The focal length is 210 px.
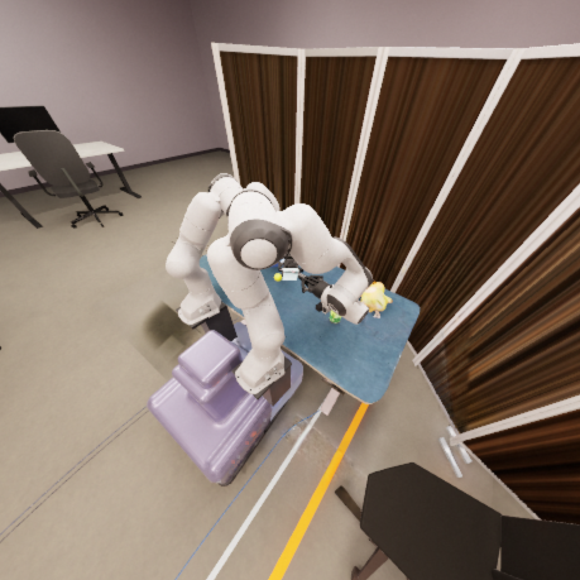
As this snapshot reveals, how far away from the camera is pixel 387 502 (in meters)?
0.790

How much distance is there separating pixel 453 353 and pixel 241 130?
2181mm

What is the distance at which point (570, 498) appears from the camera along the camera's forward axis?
81.2 centimetres

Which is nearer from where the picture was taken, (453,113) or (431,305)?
(453,113)

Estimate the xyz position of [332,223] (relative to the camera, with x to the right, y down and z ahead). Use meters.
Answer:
(0.382, -0.572, 1.794)

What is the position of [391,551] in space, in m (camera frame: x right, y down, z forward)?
(0.374, 0.967, 0.699)

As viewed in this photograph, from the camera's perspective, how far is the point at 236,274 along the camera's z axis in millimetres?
484

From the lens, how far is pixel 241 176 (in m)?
1.836

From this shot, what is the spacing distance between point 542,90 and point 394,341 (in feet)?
3.862

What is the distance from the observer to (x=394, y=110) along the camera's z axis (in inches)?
45.49

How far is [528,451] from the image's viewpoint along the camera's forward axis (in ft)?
2.919

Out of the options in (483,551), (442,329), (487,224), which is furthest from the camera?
(442,329)

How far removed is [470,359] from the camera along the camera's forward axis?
1150mm

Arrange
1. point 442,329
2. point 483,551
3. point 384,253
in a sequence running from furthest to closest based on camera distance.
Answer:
point 384,253, point 442,329, point 483,551

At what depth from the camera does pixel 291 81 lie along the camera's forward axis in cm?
142.9

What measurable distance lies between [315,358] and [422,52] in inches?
60.43

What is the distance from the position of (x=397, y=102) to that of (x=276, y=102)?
2.721 feet

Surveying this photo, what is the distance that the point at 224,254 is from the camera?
458mm

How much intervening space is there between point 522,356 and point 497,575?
2.657 ft

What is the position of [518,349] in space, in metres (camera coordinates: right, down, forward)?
(1.086, 0.286, 0.903)

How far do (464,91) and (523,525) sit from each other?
181.9cm

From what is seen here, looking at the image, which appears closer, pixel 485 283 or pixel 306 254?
pixel 306 254

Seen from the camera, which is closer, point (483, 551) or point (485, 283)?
point (483, 551)
